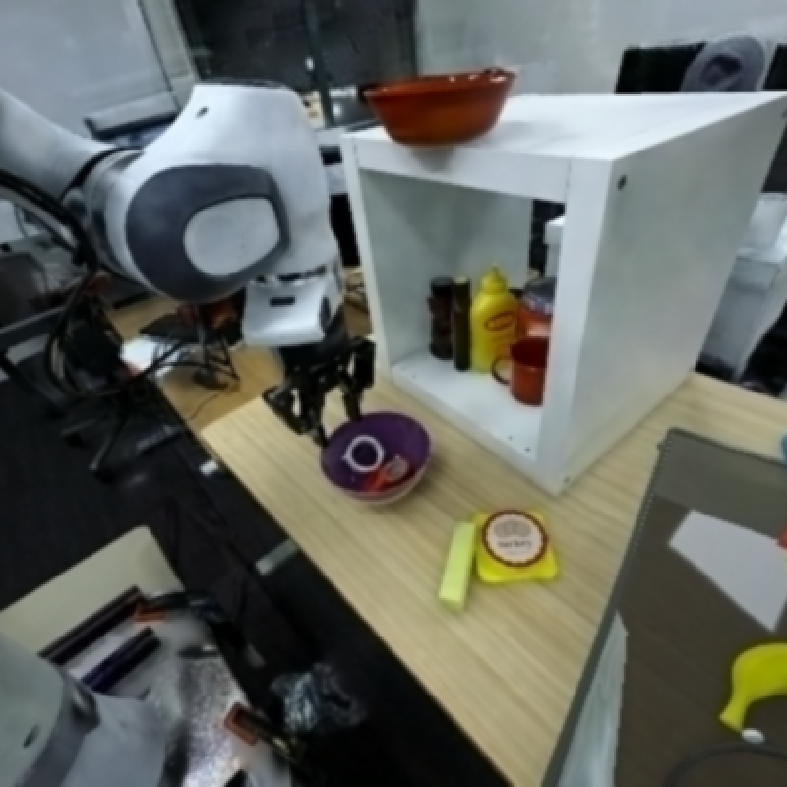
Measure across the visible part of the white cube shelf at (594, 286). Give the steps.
Real size: about 54.8 cm
Opposite edges: (372, 326), (735, 261)
Size in the image = sqrt((735 - 372)^2 + (326 - 261)^2) = 369 px
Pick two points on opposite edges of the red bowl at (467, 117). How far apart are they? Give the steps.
Real size: about 12.9 cm
Opposite edges: (377, 119), (505, 104)
Size in the image = sqrt((505 - 377)^2 + (119 - 104)^2) = 129 px
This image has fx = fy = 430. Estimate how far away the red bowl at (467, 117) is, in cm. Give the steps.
Distance = focal length * real size / size in the image = 430 * 12.9 / 129 = 43.0 cm
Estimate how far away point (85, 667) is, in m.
0.524
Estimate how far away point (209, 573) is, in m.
1.505
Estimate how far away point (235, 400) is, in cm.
106.2
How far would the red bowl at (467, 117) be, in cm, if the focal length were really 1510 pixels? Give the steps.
Distance = focal length * real size / size in the image = 1510 * 12.9 / 129 = 151.0 cm
